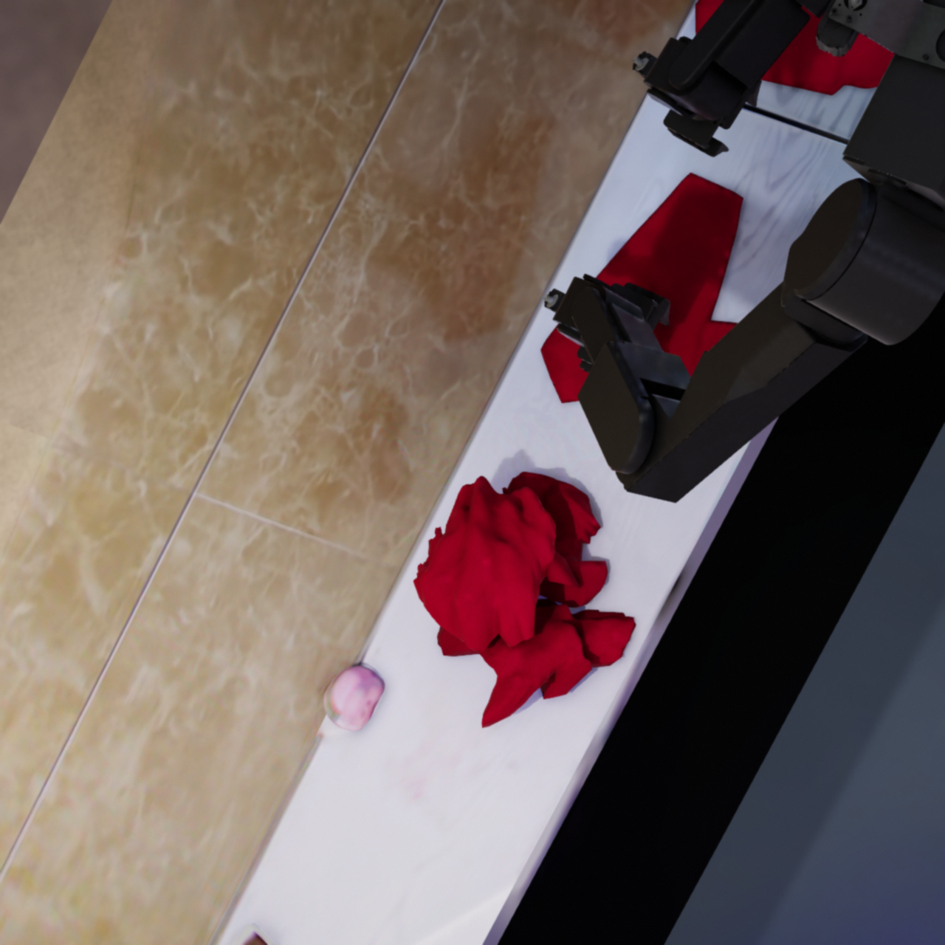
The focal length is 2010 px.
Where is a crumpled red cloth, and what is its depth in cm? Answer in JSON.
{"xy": [504, 555], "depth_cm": 246.6}
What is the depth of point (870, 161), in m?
1.813
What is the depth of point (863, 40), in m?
2.482
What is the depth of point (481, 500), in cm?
250.2
